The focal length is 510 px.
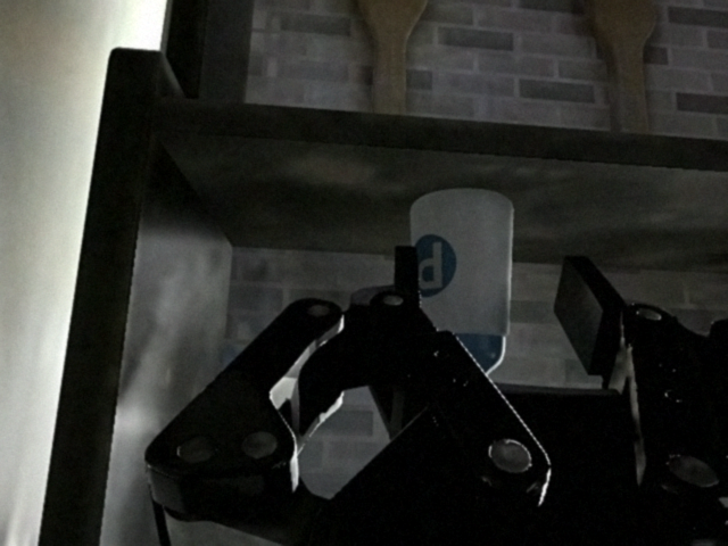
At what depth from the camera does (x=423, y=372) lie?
92 millimetres

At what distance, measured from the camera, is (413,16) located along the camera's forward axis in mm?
274

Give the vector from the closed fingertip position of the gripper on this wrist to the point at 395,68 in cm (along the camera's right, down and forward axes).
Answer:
(-2.4, -10.9, 9.5)

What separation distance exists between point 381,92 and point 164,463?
0.227m

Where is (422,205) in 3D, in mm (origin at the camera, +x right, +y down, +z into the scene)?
(19, -22, 164)

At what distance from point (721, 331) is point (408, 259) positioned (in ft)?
0.262

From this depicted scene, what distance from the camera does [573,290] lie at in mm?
155

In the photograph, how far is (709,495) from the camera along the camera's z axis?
2.67 inches

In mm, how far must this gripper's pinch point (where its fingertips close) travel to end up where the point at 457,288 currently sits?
22

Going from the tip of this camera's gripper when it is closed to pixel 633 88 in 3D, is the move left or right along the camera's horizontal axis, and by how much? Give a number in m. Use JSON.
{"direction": "right", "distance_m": 0.106}

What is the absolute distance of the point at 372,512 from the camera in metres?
0.072

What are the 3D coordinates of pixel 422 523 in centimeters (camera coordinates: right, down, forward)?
(0.8, 3.5, 7.0)

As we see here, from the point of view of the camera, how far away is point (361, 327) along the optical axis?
0.406 ft

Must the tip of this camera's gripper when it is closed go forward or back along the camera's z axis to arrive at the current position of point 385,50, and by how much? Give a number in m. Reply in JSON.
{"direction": "forward", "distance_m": 0.097}

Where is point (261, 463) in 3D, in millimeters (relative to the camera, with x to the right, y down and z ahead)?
(-16, 29, 77)

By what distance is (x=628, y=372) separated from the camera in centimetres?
10.1

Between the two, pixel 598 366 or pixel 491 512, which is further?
pixel 598 366

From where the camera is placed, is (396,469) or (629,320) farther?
(629,320)

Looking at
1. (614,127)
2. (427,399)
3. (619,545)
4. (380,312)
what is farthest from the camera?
(614,127)

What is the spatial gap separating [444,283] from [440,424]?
75 mm

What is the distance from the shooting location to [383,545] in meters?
0.067

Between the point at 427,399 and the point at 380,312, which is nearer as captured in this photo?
the point at 427,399

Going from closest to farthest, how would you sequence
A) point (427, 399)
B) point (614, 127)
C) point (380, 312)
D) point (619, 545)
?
point (619, 545) < point (427, 399) < point (380, 312) < point (614, 127)

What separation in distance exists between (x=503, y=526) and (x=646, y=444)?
2.6 cm

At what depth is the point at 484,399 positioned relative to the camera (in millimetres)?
84
